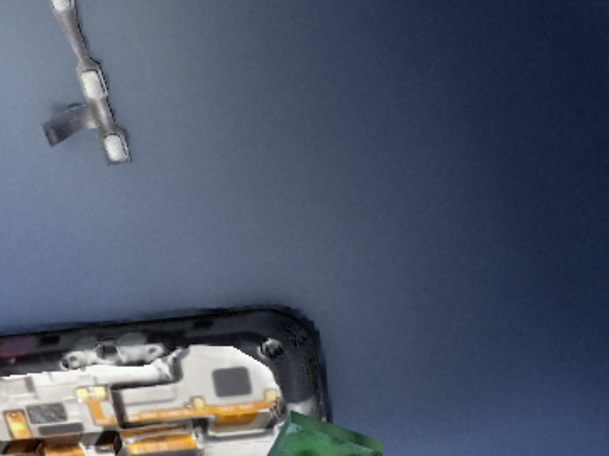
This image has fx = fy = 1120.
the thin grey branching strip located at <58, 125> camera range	7.3in
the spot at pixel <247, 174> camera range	7.6in
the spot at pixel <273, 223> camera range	7.8in
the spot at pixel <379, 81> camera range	7.3in
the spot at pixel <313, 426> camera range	4.2in
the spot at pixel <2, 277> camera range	8.0in
